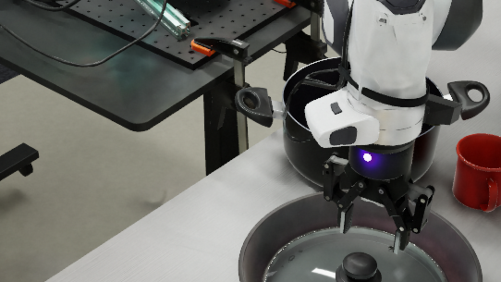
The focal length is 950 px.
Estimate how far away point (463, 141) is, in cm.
139.6
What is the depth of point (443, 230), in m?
1.291
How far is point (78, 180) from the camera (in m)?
2.891
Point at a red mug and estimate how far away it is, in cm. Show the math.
Pixel: (480, 165)
Opposite edges: (469, 207), (493, 134)
Apparent size = √((493 - 469)² + (207 - 134)²) = 77 px
True size ≈ 11.6 cm
Depth = focal length · true size / apparent size = 950 · 11.6 / 77 = 143.1 cm
